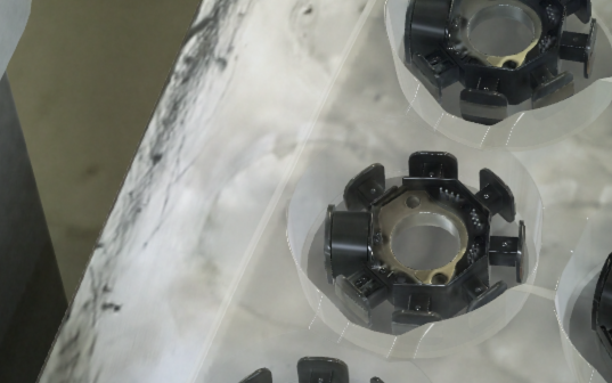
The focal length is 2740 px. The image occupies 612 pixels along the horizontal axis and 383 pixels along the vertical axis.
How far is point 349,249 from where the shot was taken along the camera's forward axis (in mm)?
1134

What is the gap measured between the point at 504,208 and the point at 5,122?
8.38 inches

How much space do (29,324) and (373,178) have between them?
182mm

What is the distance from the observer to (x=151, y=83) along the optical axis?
2.28m

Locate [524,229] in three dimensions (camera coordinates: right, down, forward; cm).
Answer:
(9.1, 1.6, 114.2)

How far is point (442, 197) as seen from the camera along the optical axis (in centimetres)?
115.1

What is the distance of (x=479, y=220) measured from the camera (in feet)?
3.75

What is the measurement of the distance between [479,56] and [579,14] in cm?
5.8

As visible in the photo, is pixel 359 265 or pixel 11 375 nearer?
pixel 359 265

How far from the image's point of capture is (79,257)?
7.178 ft

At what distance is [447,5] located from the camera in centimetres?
120.3

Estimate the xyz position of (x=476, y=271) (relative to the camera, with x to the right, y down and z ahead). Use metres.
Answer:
(0.070, 0.033, 1.129)

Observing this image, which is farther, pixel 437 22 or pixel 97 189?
pixel 97 189

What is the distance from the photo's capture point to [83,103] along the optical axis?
7.472ft

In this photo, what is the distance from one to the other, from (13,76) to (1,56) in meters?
1.23

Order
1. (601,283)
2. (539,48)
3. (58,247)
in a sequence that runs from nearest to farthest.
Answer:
(601,283) → (539,48) → (58,247)

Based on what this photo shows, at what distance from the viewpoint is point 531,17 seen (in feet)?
3.96

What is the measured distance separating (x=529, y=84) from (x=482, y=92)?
0.096 ft

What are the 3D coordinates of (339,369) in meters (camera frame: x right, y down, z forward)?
(0.013, 0.072, 1.107)

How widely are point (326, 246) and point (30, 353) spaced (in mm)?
182

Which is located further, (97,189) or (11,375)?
(97,189)

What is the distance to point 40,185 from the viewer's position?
2.23 meters

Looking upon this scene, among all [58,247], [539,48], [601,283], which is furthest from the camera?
[58,247]
